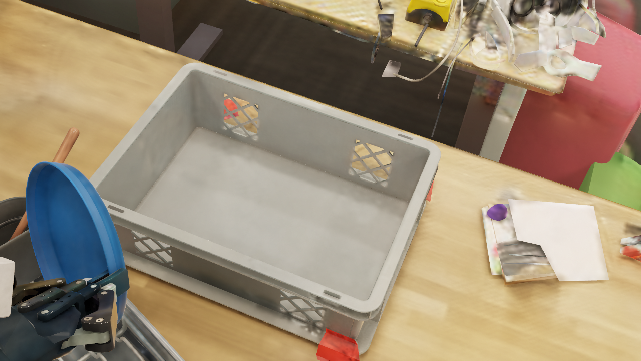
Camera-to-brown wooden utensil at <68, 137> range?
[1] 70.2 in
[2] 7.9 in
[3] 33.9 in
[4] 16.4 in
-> [3] 33.9 in
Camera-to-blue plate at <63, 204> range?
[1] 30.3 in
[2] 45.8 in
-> [1] 30.3 in
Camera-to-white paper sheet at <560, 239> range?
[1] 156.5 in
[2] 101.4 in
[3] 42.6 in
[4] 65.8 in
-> [3] 42.6 in
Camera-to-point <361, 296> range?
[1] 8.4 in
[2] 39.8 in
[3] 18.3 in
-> [2] 39.8 in
